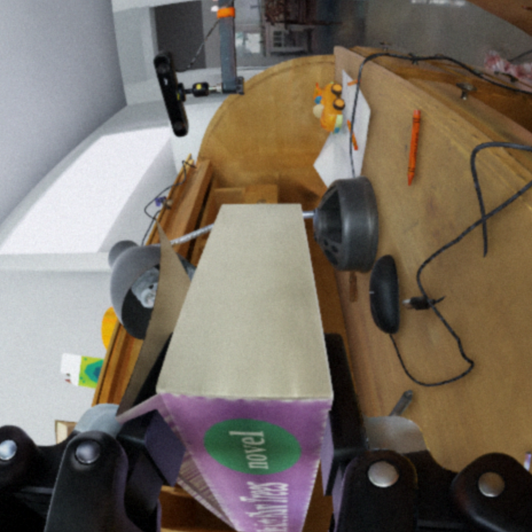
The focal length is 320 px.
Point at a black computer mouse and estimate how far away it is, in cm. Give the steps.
Pixel: (383, 280)
Endpoints: (384, 255), (384, 332)
Span in the image = 332 - 255 = 77 px
Physical span ≈ 10.2 cm
Distance from the camera = focal length · physical span / span in the image = 320 · 10.2 / 77 = 42.4 cm
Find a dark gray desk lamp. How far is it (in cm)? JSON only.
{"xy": [354, 233], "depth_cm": 47.7}
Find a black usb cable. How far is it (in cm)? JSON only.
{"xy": [416, 305], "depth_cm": 30.5}
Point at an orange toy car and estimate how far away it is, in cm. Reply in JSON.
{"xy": [329, 98], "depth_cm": 65.0}
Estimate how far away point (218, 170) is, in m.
0.899
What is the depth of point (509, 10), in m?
0.243
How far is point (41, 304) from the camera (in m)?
0.869
